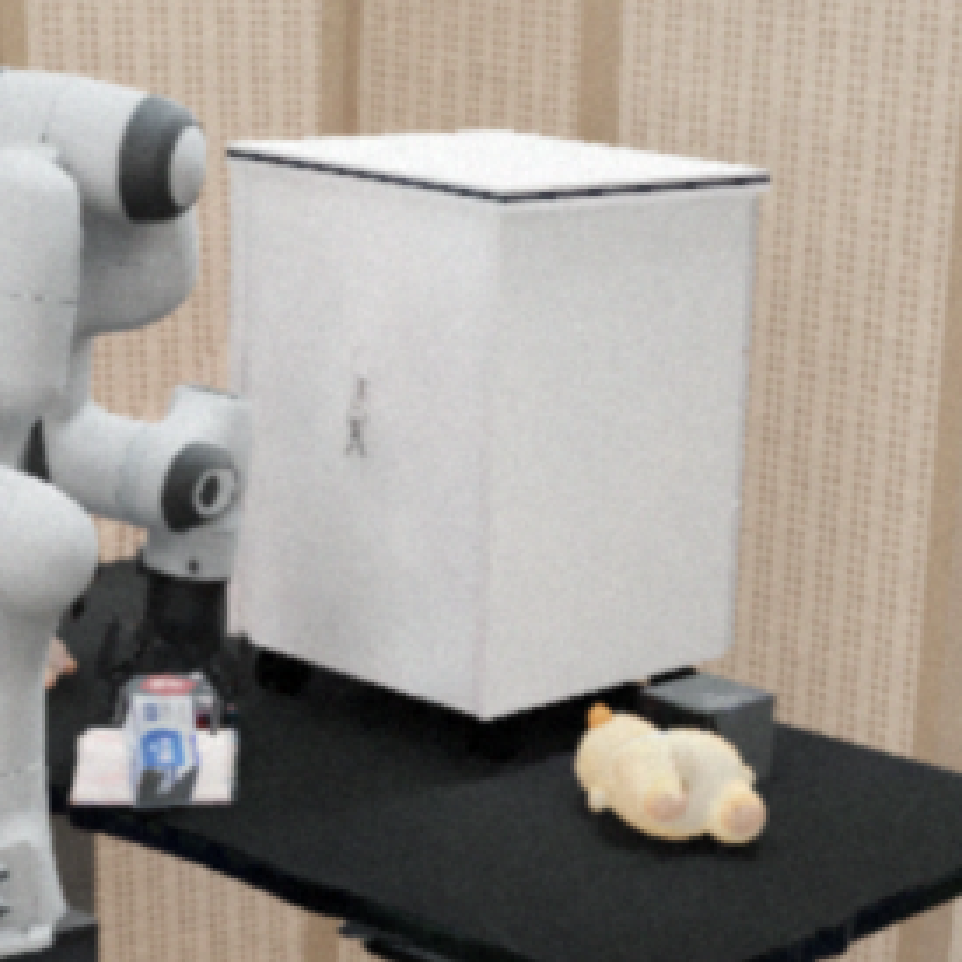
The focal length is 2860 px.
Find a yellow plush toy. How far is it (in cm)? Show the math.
Pixel: (680, 774)
Edge pixels: (658, 835), (683, 731)
Apparent span = sqrt((683 - 658)^2 + (835 - 731)^2) = 107 px
True span ≈ 10.3 cm
Depth = focal length * true span / apparent span = 2860 * 10.3 / 107 = 275.3 cm
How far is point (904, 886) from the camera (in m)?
2.62
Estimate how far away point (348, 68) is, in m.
3.73
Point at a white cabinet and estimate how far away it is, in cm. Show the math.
Pixel: (568, 390)
Edge pixels: (498, 130), (498, 761)
Apparent span = 761 - 130 = 631 px
True span ≈ 68.1 cm
Depth = focal length * true span / apparent span = 2860 * 68.1 / 631 = 308.7 cm
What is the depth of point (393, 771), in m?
2.86
